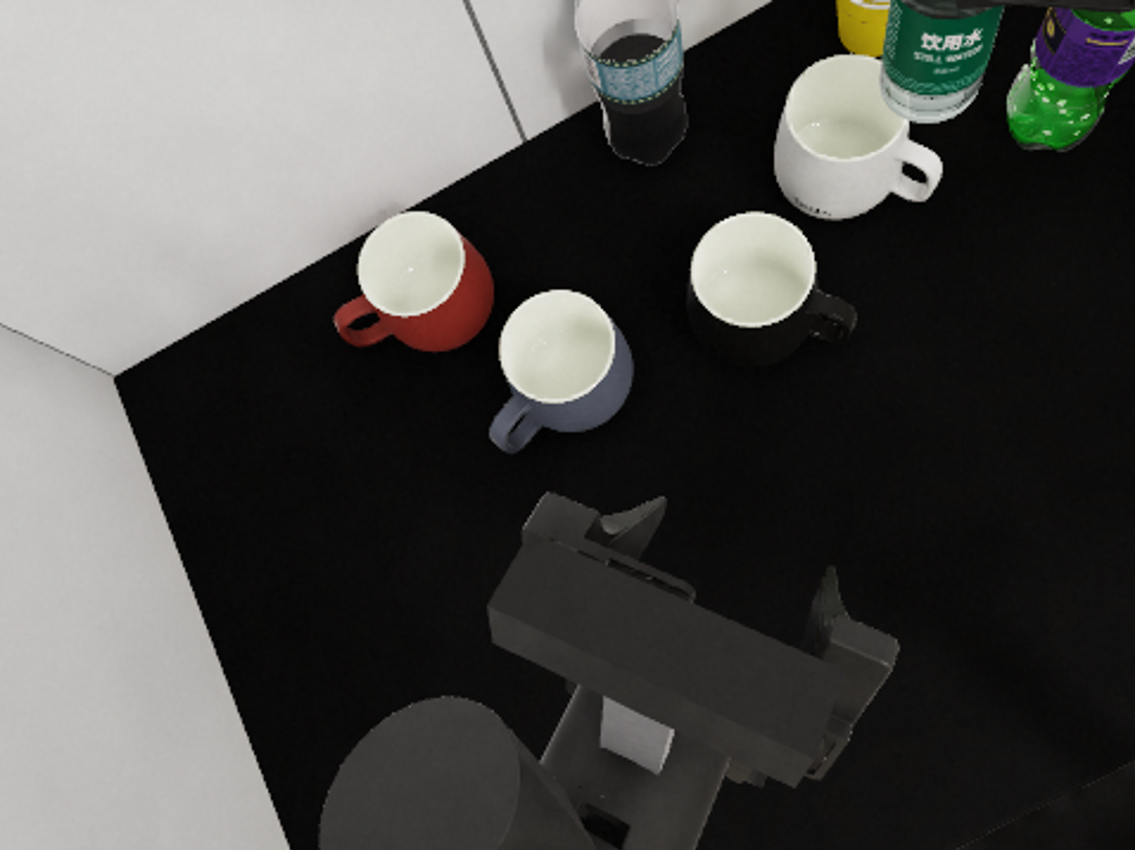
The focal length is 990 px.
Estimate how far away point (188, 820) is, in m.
0.639
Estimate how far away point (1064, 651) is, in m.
0.658
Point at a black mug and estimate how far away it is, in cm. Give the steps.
Location: (746, 309)
Endpoints: (711, 228), (793, 351)
Apparent span = √((793 - 711)² + (351 - 228)²) = 148 px
Physical span ≈ 10.9 cm
Distance from the camera = focal length · physical span / apparent span = 990 · 10.9 / 148 = 72.9 cm
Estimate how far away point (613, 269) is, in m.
0.785
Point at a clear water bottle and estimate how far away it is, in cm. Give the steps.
Location: (936, 53)
Endpoints: (883, 54), (985, 67)
Apparent span = √((985 - 883)² + (67 - 54)²) = 103 px
Physical span ≈ 5.6 cm
Distance from the camera = focal length · physical span / apparent span = 990 · 5.6 / 103 = 53.8 cm
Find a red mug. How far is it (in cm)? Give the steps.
Location: (409, 281)
Endpoints: (358, 276), (493, 286)
Apparent span = √((493 - 358)² + (286 - 276)²) = 135 px
Physical span ≈ 10.2 cm
Distance from the camera = focal length · physical span / apparent span = 990 · 10.2 / 135 = 74.8 cm
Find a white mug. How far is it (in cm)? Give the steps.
Location: (841, 136)
Endpoints: (799, 76), (878, 203)
Apparent span = √((878 - 799)² + (203 - 76)²) = 150 px
Physical span ≈ 11.1 cm
Distance from the camera = focal length · physical span / apparent span = 990 · 11.1 / 150 = 73.3 cm
